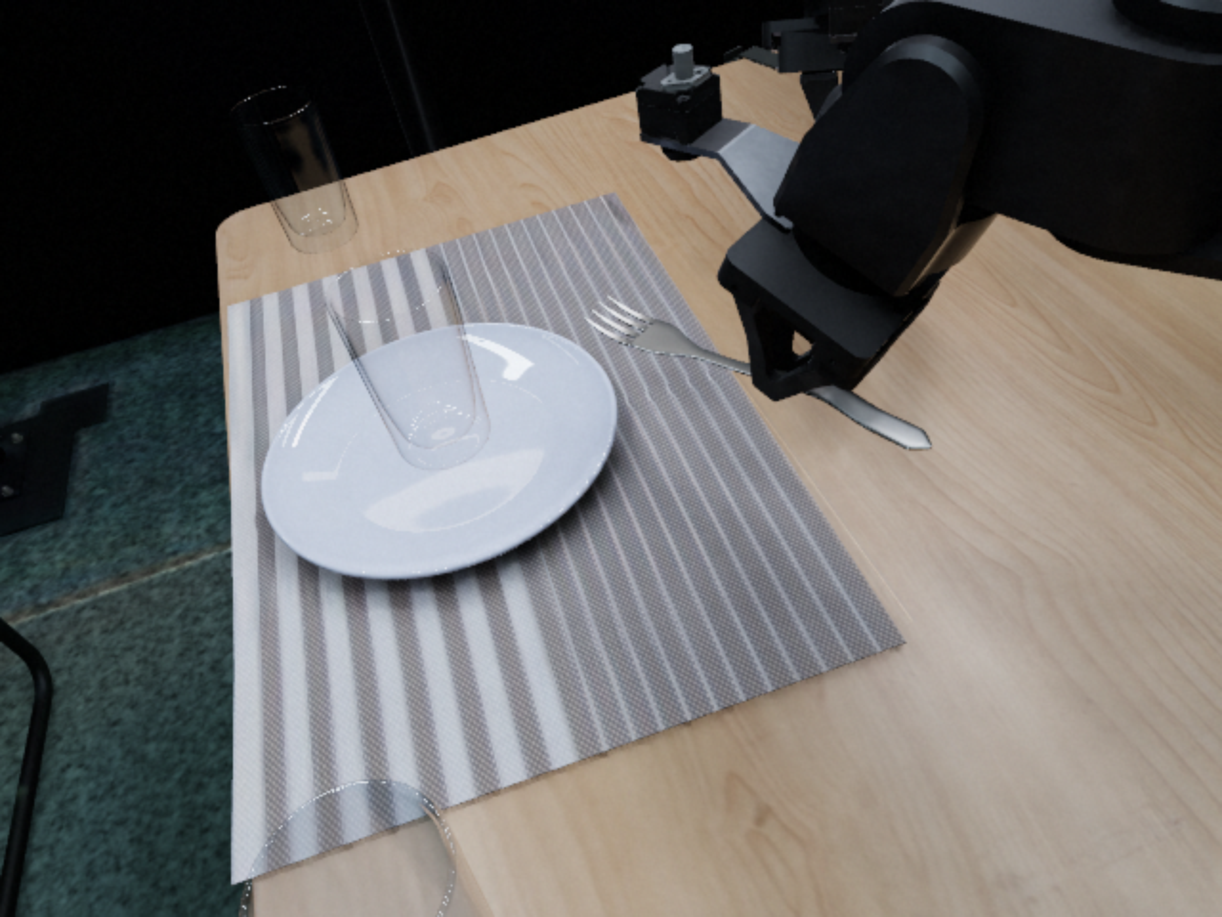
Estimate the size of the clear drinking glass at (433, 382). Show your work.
Physical size ≈ 12.0 cm
Edges: (370, 256), (471, 457)
Apparent size = √((471 − 370)² + (457 − 256)²) = 225 px
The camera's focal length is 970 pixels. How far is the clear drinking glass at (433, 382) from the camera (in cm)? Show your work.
Depth = focal length × physical size / apparent size = 970 × 12.0 / 225 = 51.7 cm
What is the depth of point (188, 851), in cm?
120.7
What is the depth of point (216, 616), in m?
1.476
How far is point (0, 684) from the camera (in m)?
1.447
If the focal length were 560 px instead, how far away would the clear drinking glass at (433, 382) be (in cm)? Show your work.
Depth = focal length × physical size / apparent size = 560 × 12.0 / 225 = 29.9 cm
